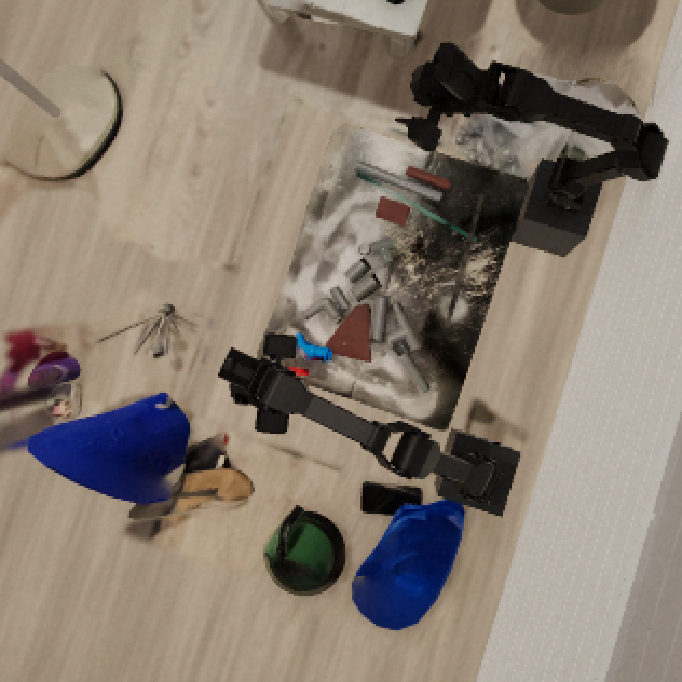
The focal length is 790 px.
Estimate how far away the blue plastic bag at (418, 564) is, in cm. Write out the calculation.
True size ≈ 17.7 cm
Edges: (381, 539), (445, 582)
Size in the image = √((445 − 381)² + (582 − 539)²) = 77 px
Distance from the camera = focal length × true size ÷ size in the image = 790 × 17.7 ÷ 77 = 181.6 cm
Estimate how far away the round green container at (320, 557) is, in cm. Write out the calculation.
True size ≈ 19.3 cm
Edges: (276, 582), (334, 524)
Size in the image = √((334 − 276)² + (582 − 524)²) = 82 px
Distance from the camera = focal length × true size ÷ size in the image = 790 × 19.3 ÷ 82 = 185.9 cm
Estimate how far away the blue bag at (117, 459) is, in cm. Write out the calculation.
True size ≈ 33.0 cm
Edges: (64, 476), (189, 438)
Size in the image = √((189 − 64)² + (476 − 438)²) = 131 px
Distance from the camera = focal length × true size ÷ size in the image = 790 × 33.0 ÷ 131 = 199.0 cm
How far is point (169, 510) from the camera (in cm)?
191.2
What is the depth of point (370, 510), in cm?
189.4
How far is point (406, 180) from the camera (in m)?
1.705
